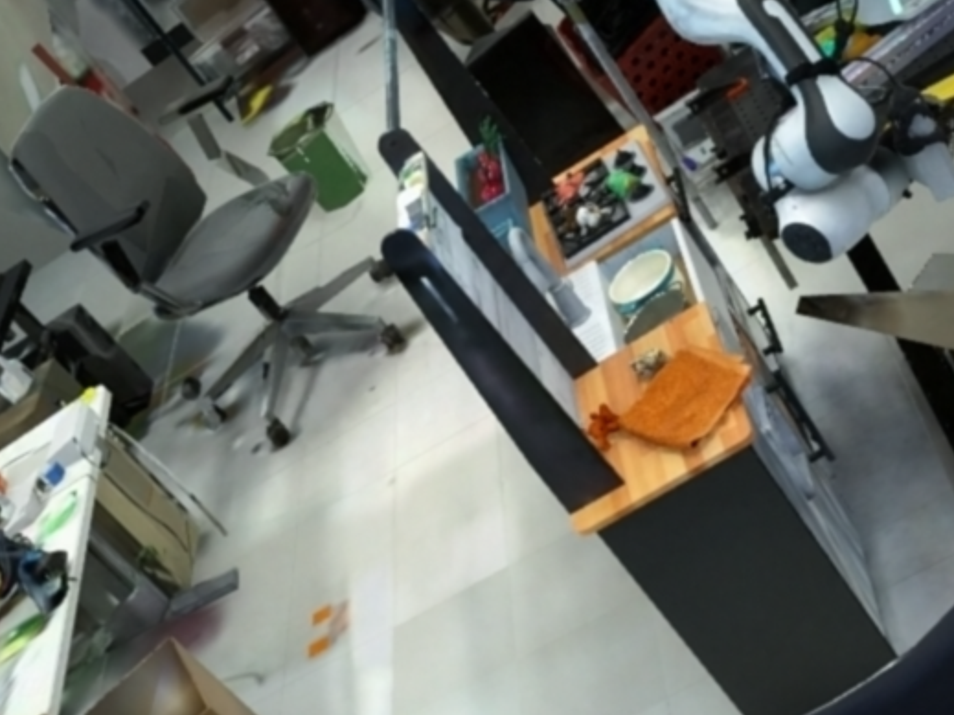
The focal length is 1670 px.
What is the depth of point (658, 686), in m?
2.997
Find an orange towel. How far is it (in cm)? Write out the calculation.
Location: (670, 407)
Opposite edges: (649, 442), (724, 354)
Size in pixels = √((724 - 649)² + (442 - 354)²) = 116 px
Physical size ≈ 17.6 cm
Distance from the camera = focal length · physical size / size in pixels = 1670 · 17.6 / 116 = 253.4 cm
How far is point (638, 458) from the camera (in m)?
2.456
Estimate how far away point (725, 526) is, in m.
2.484
